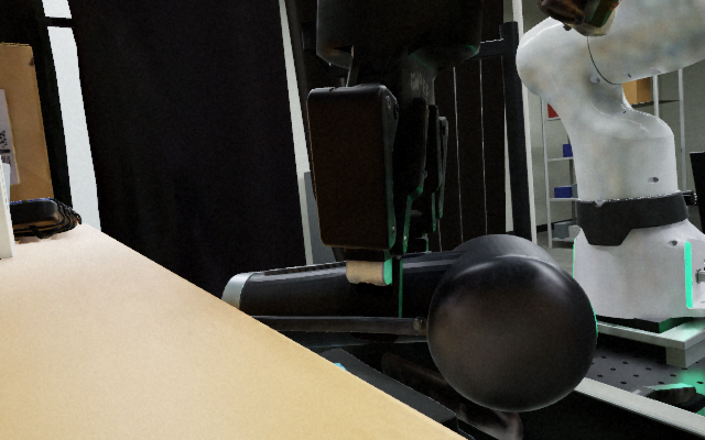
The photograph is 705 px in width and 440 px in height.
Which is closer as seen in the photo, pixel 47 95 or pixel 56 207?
pixel 56 207

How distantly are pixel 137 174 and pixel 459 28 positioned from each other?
1288mm

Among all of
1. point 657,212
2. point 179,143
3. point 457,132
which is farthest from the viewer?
point 457,132

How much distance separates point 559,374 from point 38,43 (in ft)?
4.540

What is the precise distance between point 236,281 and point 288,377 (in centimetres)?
15.3

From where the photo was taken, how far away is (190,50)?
1365 mm

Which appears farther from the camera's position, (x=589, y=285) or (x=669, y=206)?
(x=589, y=285)

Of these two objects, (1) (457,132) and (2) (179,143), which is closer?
(2) (179,143)

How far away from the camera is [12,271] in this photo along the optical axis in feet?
1.159

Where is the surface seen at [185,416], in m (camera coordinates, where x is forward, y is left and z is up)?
(0.097, 0.033, -0.039)

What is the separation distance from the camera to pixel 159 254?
138.3 centimetres

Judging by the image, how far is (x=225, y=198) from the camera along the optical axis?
4.749 feet

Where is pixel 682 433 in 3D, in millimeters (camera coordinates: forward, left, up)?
(216, -144, -94)

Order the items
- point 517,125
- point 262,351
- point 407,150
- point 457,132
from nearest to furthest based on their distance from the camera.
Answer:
point 262,351 → point 407,150 → point 517,125 → point 457,132

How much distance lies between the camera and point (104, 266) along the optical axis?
330 millimetres

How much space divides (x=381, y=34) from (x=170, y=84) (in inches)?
50.37

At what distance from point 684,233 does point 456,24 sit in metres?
0.526

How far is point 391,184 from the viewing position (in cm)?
17.9

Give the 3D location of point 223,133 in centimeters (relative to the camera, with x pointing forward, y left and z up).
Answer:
(142.8, 37.4, 25.0)

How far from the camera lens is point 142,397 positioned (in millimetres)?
108

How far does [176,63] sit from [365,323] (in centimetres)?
131.9

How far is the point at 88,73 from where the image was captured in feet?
4.017

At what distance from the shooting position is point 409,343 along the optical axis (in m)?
0.401
